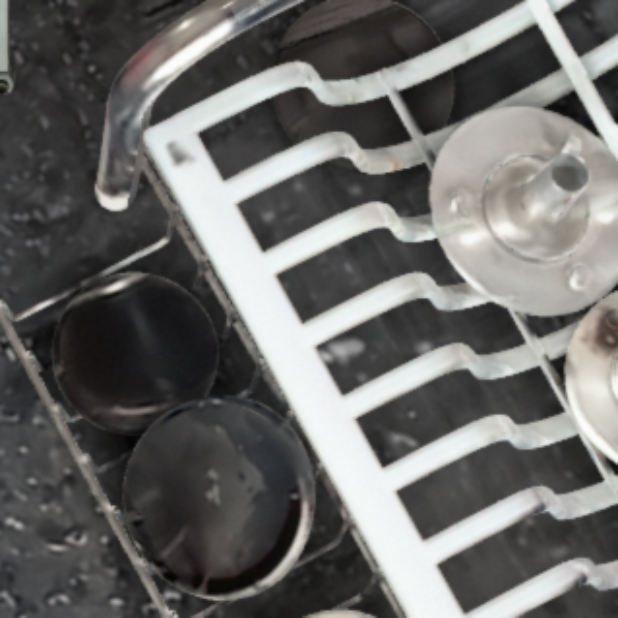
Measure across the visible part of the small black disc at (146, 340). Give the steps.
Actual size ≈ 6.1 cm
Endpoints: (62, 391), (203, 307)
Apparent size = √((203 - 62)² + (391 - 307)²) = 164 px
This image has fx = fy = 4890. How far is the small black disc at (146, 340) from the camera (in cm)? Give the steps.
Depth = focal length × actual size / apparent size = 4890 × 6.1 / 164 = 181.9 cm
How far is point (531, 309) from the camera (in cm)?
181.4
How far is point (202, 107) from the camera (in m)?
1.752
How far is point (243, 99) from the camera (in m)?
1.754
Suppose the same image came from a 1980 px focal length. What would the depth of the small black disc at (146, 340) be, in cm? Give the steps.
Depth = focal length × actual size / apparent size = 1980 × 6.1 / 164 = 73.6 cm
